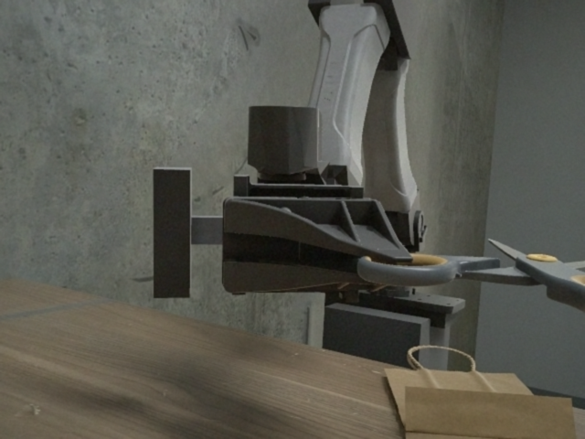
Q: Which of these is closer to the viewer: the surface at x=123, y=363 or the surface at x=168, y=92?
A: surface at x=123, y=363
Q: So which is further, the brown paper bag at x=467, y=399 or the scissors at x=570, y=292?
A: brown paper bag
Q: Which of the surface at x=261, y=74 and the surface at x=168, y=358 is the camera farther from?
A: surface at x=261, y=74
Q: What's the depth of the surface at x=178, y=328 in this frame (cm)? Leave out the unit.
A: 64.3
